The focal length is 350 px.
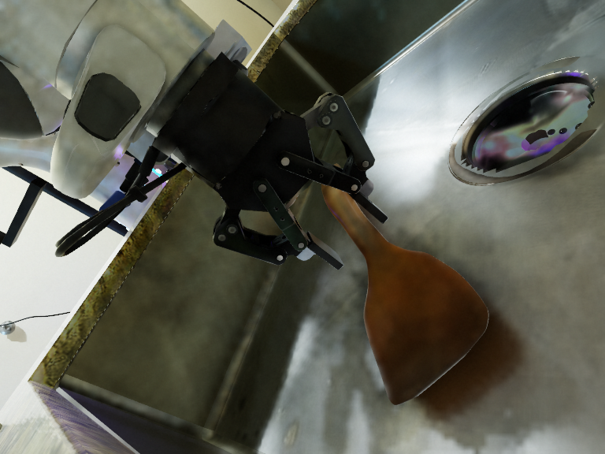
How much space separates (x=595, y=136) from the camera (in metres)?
0.21

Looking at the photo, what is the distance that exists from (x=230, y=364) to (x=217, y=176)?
8.48 inches

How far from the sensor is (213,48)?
271mm

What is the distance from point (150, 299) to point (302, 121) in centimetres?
21.5

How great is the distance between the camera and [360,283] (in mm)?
292

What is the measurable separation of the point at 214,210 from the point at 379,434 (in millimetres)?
278

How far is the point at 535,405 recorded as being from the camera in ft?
0.49

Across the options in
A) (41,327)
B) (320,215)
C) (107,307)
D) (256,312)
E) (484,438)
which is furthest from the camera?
(41,327)

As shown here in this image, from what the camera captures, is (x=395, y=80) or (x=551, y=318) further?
(x=395, y=80)

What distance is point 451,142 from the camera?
1.022ft

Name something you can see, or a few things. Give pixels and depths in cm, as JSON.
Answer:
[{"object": "wooden spatula", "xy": [440, 306], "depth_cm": 19.9}]

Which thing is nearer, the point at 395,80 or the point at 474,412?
the point at 474,412

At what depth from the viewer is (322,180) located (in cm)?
25.3

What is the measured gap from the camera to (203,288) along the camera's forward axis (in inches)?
14.25

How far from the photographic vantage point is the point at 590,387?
0.14 meters

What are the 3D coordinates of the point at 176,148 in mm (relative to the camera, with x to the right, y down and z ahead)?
(-78, -48, 219)

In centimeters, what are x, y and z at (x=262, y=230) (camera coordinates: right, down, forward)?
(-4.8, 0.4, 42.8)

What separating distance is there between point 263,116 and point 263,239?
4.23 inches
